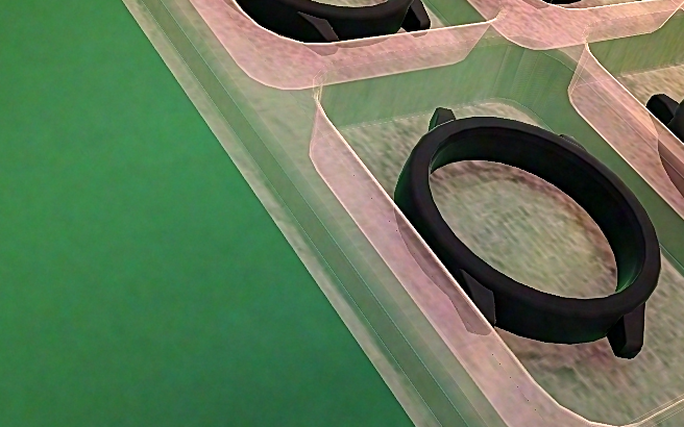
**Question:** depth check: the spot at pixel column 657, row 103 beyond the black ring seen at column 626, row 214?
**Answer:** yes

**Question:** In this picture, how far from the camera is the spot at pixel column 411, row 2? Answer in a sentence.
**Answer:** That's 8.3 in.

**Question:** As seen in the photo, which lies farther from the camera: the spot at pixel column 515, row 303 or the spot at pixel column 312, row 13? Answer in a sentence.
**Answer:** The spot at pixel column 312, row 13 is further.

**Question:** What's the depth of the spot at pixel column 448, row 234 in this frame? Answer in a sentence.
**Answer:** It's roughly 6.3 in from the lens.

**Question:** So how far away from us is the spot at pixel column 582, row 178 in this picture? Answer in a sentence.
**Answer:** The spot at pixel column 582, row 178 sits about 7.4 in away.

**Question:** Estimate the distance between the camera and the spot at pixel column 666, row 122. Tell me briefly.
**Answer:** Somewhere near 8.5 in.

